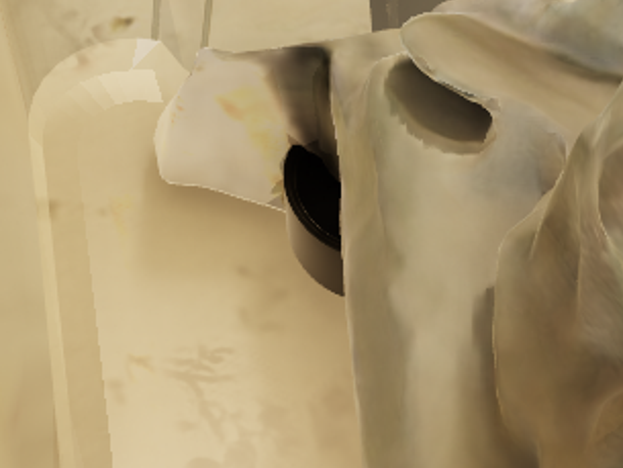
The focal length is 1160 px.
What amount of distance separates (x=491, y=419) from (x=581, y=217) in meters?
0.055

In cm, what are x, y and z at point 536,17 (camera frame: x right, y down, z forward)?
(5.3, -5.1, 27.3)

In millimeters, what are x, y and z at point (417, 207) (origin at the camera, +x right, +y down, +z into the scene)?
(24, -6, 265)

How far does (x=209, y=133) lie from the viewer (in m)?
0.343

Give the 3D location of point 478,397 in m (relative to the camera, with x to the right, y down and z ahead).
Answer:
(0.035, 0.034, 0.241)

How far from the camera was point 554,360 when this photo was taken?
228mm

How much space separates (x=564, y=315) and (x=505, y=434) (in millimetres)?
28

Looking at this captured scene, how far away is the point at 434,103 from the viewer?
282 mm

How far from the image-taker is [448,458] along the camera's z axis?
0.767ft

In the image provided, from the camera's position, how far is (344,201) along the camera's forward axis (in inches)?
11.57

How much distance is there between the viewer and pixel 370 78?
28.6cm

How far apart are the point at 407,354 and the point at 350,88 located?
0.080 meters

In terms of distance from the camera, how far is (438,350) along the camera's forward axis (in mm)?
246

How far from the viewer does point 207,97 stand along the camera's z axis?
326 millimetres

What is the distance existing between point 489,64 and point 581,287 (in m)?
0.073

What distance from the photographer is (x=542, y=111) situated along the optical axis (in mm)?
264
